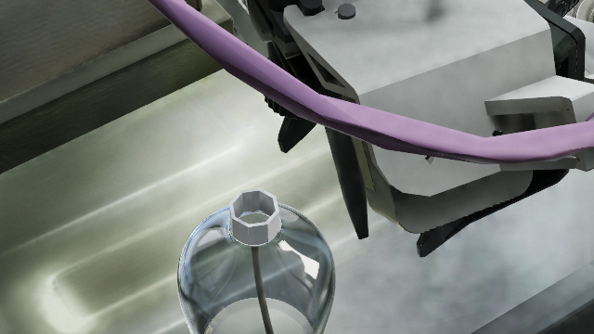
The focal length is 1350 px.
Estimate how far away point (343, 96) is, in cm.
37.3
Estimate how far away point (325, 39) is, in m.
0.371
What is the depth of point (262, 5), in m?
0.395
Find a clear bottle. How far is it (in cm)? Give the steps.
Position in the image: (220, 289)
Opposite edges: (179, 260), (333, 260)
Apparent size = 333 - 179 = 154 px
True size ≈ 6.7 cm
Distance from the camera = focal length × true size / apparent size = 1350 × 6.7 / 154 = 58.7 cm
